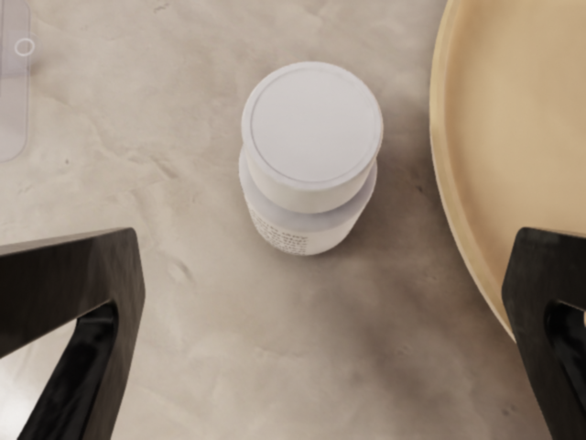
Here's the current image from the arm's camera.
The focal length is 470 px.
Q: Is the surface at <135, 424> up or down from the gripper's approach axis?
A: Down.
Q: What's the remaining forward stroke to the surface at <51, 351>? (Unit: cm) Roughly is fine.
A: 4 cm.
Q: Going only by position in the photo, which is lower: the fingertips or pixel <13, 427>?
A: Pixel <13, 427>.
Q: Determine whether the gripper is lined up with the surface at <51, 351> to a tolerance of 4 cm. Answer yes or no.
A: No.
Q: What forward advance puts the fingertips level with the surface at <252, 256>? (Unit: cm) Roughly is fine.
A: 5 cm.
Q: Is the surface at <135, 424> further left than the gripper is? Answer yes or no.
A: Yes.
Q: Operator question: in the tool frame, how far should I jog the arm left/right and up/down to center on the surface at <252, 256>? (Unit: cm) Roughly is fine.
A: 2 cm to the left, then 3 cm down.
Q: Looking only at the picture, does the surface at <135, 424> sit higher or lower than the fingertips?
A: Lower.
